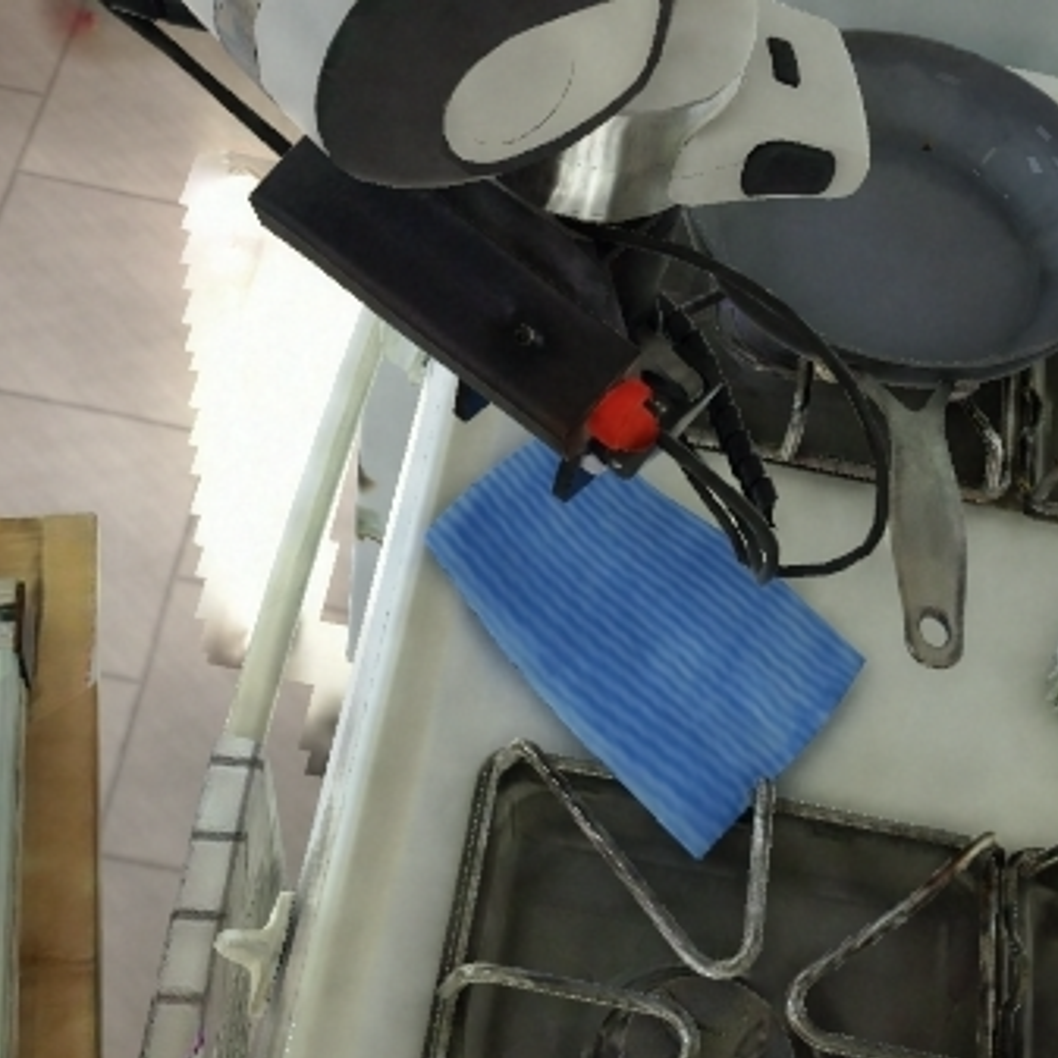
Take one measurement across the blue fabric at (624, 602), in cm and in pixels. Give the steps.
Actual span ≈ 18.2 cm
Opposite edges: (493, 471), (787, 765)
Span in pixels = sqrt((787 - 493)^2 + (765 - 471)^2) = 416 px
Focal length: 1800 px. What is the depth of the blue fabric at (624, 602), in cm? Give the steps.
Distance = focal length * actual span / span in pixels = 1800 * 18.2 / 416 = 78.8 cm
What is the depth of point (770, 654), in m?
0.78
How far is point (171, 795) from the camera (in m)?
1.69
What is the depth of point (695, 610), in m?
0.78
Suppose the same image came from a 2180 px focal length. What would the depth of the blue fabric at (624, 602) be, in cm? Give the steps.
Distance = focal length * actual span / span in pixels = 2180 * 18.2 / 416 = 95.4 cm
